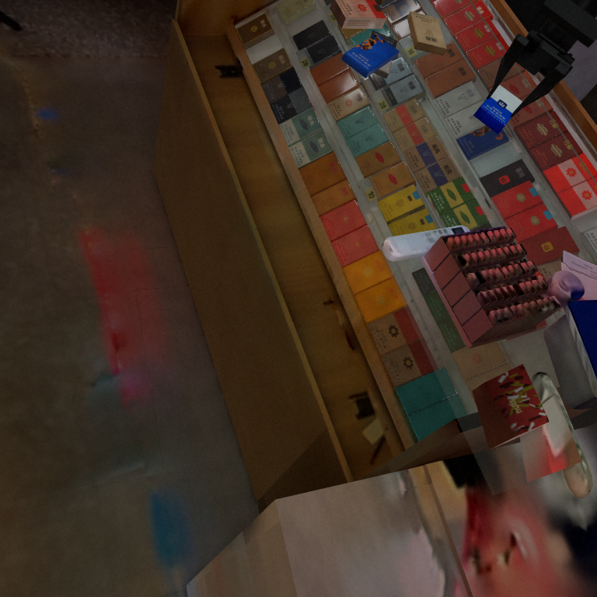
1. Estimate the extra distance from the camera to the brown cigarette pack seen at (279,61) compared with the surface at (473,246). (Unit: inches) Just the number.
25.7
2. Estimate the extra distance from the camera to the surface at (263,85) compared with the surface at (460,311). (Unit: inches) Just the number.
25.8
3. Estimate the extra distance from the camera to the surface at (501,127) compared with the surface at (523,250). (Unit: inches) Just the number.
8.0
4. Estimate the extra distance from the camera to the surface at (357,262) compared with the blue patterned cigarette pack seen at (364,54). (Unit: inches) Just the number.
9.3
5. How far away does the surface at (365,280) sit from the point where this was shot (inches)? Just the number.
45.7
